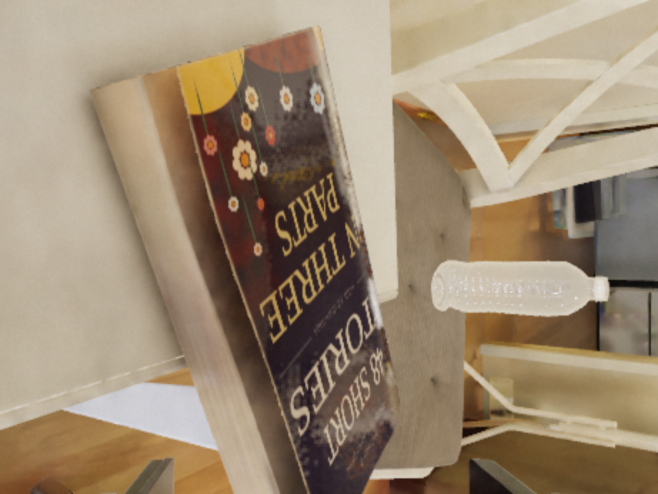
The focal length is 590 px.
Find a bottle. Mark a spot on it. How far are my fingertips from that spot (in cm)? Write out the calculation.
Where the fingertips would meet: at (319, 479), depth ≈ 18.6 cm
Bottle: at (553, 279), depth ≈ 66.0 cm
Ahead = object depth − fingertip depth = 66.0 − 18.6 = 47.4 cm
Right of the fingertips ≈ 28.9 cm
Down from the fingertips ≈ -4.5 cm
Distance = √(ahead² + right² + down²) = √(47.4² + 28.9² + (-4.5)²) = 55.7 cm
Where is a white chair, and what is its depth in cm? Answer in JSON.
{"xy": [438, 62], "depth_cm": 56.0}
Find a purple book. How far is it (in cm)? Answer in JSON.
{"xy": [246, 176], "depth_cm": 19.2}
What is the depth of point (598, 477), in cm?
160.7
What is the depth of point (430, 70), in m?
0.572
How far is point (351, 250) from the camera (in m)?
0.256
